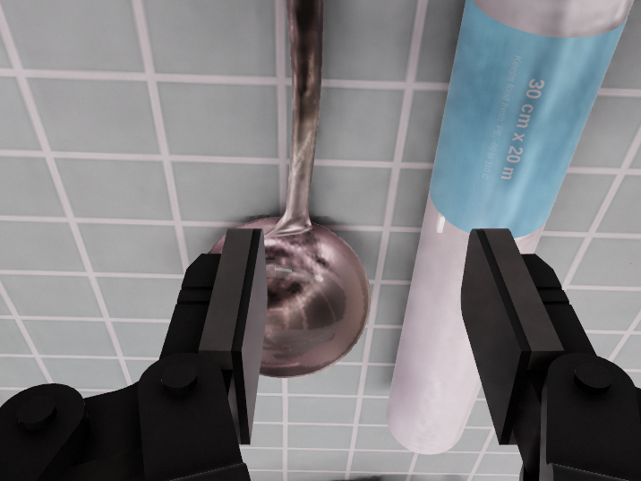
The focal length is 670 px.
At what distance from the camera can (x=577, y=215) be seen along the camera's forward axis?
29.6 centimetres

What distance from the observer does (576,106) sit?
0.199 m

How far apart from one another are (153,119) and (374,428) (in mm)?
279

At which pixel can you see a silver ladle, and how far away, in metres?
(314, 267), 0.310 metres

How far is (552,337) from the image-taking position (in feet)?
0.340

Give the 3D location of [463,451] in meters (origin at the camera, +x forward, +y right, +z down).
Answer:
(0.476, 0.103, 0.152)

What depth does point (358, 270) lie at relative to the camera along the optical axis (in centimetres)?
29.3

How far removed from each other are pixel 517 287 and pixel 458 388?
0.711 feet

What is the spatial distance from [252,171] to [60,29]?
8.9 centimetres

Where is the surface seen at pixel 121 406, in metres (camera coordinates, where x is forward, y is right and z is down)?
(0.097, -0.029, 0.024)

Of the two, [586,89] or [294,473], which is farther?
[294,473]

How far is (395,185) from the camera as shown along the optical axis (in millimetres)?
283

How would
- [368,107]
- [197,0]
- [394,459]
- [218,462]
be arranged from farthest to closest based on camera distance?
1. [394,459]
2. [368,107]
3. [197,0]
4. [218,462]

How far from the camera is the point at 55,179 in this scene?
282mm

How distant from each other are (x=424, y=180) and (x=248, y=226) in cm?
8.0

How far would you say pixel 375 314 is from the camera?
1.157 feet

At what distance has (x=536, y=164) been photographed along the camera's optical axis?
0.213 metres

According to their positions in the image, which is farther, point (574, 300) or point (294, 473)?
point (294, 473)
